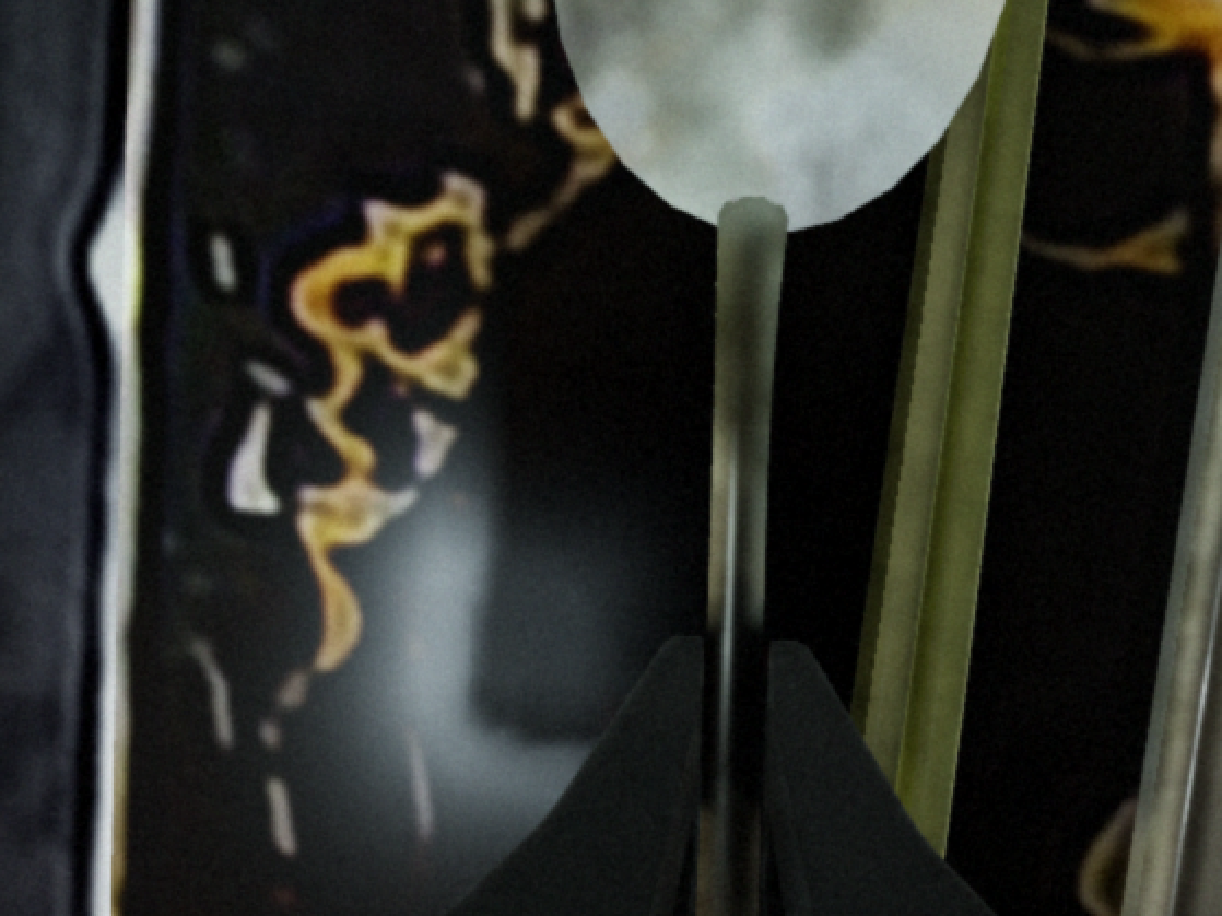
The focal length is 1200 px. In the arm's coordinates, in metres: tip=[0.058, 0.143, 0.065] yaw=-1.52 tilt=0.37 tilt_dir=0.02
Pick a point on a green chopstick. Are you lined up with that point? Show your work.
Green chopstick: at (930, 718)
Where the gripper would land: (733, 567)
Offset right in the image ~ 0.023 m
Offset up in the image ~ -0.015 m
Image right, in the arm's axes = (cos(yaw), sin(yaw)) = (cos(-1.52), sin(-1.52)) = (0.051, -0.999)
Image up, in the arm's axes = (-sin(yaw), cos(yaw)) = (0.999, 0.051)
Move = offset right * image right + offset up * image up = 0.023 * (0.051, -0.999) + (-0.015) * (0.999, 0.051) = (-0.014, -0.024) m
Target = tip + move = (0.058, 0.143) + (-0.014, -0.024) = (0.044, 0.119) m
Distance to move = sqrt((-0.014)**2 + (-0.024)**2) = 0.028 m
Lined up (within 0.02 m)? 0.028 >= 0.02, so no
